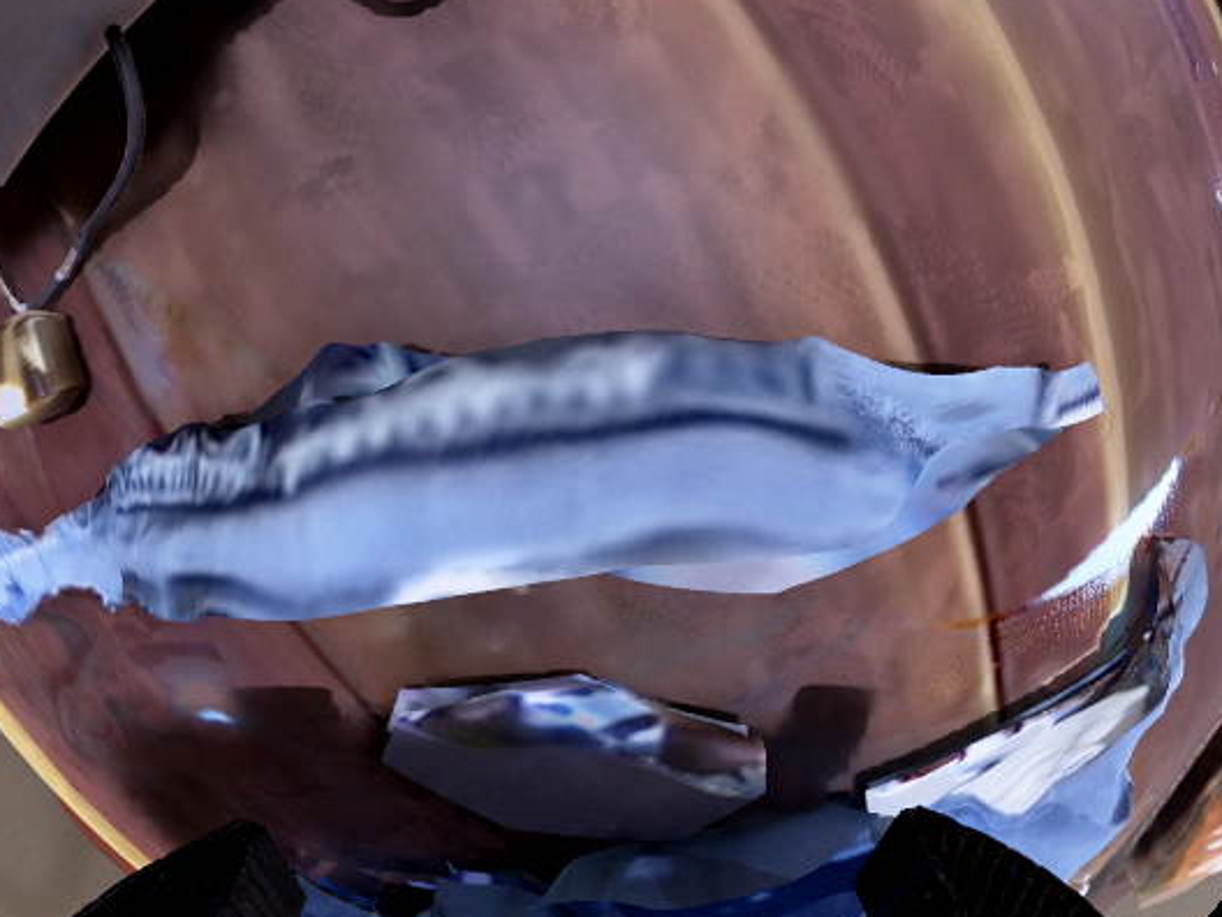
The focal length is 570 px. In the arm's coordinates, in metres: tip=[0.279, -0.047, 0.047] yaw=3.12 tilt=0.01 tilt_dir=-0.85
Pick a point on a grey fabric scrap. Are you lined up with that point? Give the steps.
Grey fabric scrap: pixel (505, 767)
Where the gripper would land: (581, 740)
Offset right in the image ≈ -0.017 m
Offset up in the image ≈ -0.008 m
Image right, in the arm's axes = (cos(yaw), sin(yaw)) = (cos(3.12), sin(3.12)) = (-1.000, 0.022)
Image up, in the arm's axes = (-sin(yaw), cos(yaw)) = (-0.022, -1.000)
Move = offset right · image right + offset up · image up = -0.017 · (-1.000, 0.022) + (-0.008) · (-0.022, -1.000) = (0.017, 0.008) m
Goal = tip + move = (0.279, -0.047) + (0.017, 0.008) = (0.296, -0.039) m
Distance to move = √(0.017² + 0.008²) = 0.019 m
Lined up (within 0.02 m)? 0.019 < 0.02, so yes
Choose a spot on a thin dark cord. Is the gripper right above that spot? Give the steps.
Thin dark cord: pixel (137, 144)
Where the gripper would land: (581, 740)
Offset right in the image ≈ -0.078 m
Offset up in the image ≈ 0.124 m
Image right, in the arm's axes = (cos(yaw), sin(yaw)) = (cos(3.12), sin(3.12)) = (-1.000, 0.022)
Image up, in the arm's axes = (-sin(yaw), cos(yaw)) = (-0.022, -1.000)
Move = offset right · image right + offset up · image up = -0.078 · (-1.000, 0.022) + 0.124 · (-0.022, -1.000) = (0.075, -0.126) m
Goal = tip + move = (0.279, -0.047) + (0.075, -0.126) = (0.354, -0.173) m
Distance to move = √(0.075² + (-0.126)²) = 0.147 m
Lined up (within 0.02 m)? 0.147 ≥ 0.02, so no
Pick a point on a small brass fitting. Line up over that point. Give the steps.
Small brass fitting: pixel (19, 350)
Where the gripper would land: (581, 740)
Offset right in the image ≈ -0.120 m
Offset up in the image ≈ 0.088 m
Image right, in the arm's axes = (cos(yaw), sin(yaw)) = (cos(3.12), sin(3.12)) = (-1.000, 0.022)
Image up, in the arm's axes = (-sin(yaw), cos(yaw)) = (-0.022, -1.000)
Move = offset right · image right + offset up · image up = -0.120 · (-1.000, 0.022) + 0.088 · (-0.022, -1.000) = (0.118, -0.091) m
Goal = tip + move = (0.279, -0.047) + (0.118, -0.091) = (0.397, -0.138) m
Distance to move = √(0.118² + (-0.091)²) = 0.149 m
Lined up before the move (within 0.02 m)? 0.149 ≥ 0.02, so no
